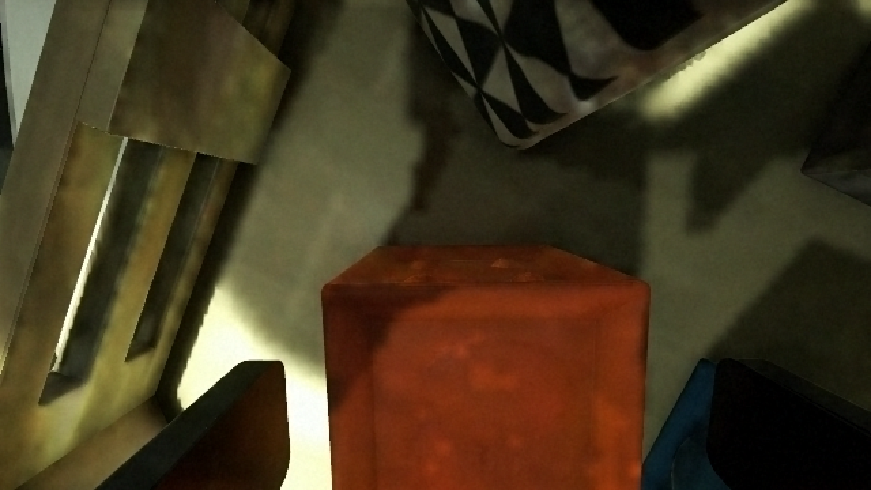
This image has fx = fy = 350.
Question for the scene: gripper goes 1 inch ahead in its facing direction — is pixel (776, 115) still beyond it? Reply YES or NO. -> YES
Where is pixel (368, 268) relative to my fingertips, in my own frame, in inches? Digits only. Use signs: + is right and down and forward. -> -1.0, -0.9, 0.3
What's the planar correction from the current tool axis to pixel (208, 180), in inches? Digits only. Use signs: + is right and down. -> -3.0, -1.7
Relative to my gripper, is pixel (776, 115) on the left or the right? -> right
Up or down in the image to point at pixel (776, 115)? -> up
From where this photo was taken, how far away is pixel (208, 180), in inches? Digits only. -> 3.8
